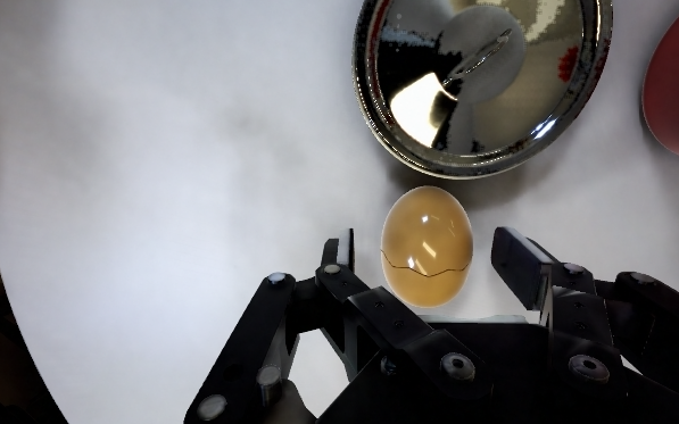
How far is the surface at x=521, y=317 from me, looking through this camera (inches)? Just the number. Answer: 3.6
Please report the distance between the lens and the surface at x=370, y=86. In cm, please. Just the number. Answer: 13.3
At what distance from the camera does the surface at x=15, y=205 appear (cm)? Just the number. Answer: 19.1
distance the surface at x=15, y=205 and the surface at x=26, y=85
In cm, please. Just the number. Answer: 7.3
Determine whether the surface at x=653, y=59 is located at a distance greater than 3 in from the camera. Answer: yep
